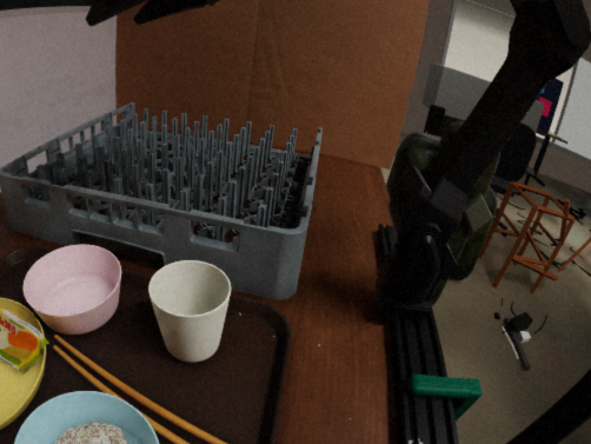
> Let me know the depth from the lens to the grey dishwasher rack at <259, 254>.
39.7 cm
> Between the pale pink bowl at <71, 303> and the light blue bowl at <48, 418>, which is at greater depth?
the pale pink bowl
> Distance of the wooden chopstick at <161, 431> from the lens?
24.2 cm
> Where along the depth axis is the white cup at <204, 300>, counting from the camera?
34.8 cm
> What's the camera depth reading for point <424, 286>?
37.8 cm
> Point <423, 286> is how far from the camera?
37.8 cm
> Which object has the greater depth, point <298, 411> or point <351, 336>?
point <351, 336>
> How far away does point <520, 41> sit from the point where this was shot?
25.7 cm
